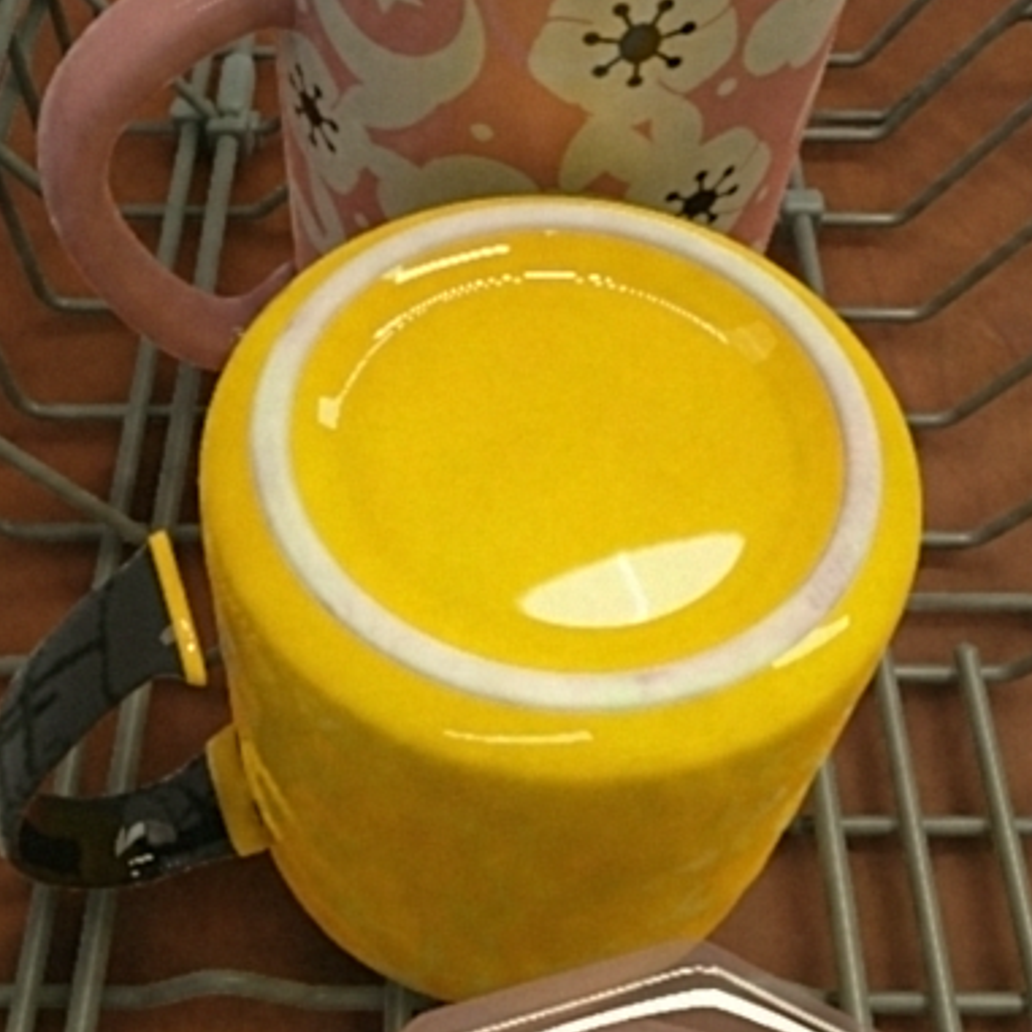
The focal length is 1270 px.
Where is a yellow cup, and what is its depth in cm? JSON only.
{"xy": [583, 597], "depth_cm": 13.2}
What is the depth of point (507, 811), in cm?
12.7
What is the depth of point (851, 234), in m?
0.296
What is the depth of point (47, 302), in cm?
27.0
